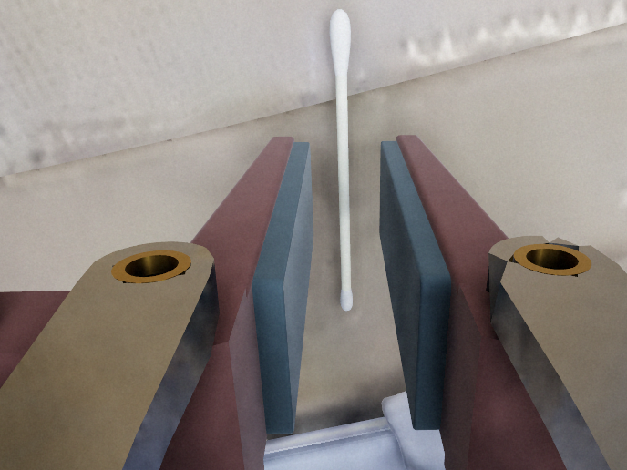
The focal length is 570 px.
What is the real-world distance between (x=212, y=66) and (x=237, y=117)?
0.034 feet

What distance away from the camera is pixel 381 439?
127 millimetres

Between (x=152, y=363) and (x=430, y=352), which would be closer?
(x=152, y=363)

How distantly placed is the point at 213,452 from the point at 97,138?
91mm

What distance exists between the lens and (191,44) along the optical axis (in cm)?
11.4

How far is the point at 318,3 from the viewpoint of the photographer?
4.34 inches

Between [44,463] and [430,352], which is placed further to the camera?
[430,352]

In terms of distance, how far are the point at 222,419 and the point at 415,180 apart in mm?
49

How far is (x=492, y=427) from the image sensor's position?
4.5 centimetres

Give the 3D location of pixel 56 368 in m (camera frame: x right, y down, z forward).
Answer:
(-0.015, 0.008, 0.033)

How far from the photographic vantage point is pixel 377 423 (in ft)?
0.44

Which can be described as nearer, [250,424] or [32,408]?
[32,408]

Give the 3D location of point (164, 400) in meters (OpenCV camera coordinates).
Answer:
(-0.008, 0.009, 0.032)

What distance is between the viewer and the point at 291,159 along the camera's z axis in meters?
0.10

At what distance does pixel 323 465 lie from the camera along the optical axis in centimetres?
12.9

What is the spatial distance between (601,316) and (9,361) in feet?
0.14

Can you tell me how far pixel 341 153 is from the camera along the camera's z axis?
0.12 m

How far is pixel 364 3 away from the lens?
11.0cm

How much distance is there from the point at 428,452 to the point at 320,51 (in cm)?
8.6

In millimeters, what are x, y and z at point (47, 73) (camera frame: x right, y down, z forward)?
(-51, -31, 117)

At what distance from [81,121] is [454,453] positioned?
100 millimetres
